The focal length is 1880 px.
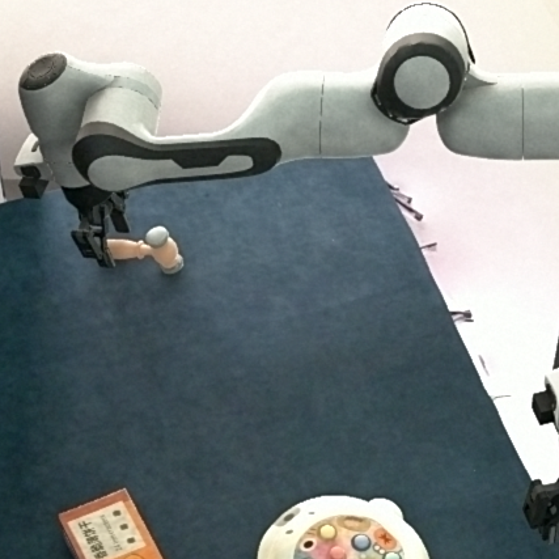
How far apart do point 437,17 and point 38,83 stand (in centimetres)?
51.0

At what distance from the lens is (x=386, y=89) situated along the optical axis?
2.285m

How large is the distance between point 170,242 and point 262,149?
0.311m

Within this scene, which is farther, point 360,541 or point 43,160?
point 43,160

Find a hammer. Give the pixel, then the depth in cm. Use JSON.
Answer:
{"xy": [169, 261], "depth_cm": 260.7}

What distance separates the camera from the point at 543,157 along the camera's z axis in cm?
236.3

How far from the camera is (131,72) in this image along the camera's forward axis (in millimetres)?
2401

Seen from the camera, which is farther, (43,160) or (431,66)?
(43,160)

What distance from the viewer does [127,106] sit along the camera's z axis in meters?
2.361

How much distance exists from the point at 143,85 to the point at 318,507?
0.580 metres

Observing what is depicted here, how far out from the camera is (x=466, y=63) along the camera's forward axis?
2.324 meters

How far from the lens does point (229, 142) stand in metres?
2.336

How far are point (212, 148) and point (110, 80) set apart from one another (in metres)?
0.169

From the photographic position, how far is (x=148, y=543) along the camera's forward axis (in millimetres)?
2294

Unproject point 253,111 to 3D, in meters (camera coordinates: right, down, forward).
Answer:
(-0.033, -0.211, 2.355)

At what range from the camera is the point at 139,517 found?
7.621 ft

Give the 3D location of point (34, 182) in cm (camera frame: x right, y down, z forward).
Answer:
(-32.9, -13.0, 251.5)
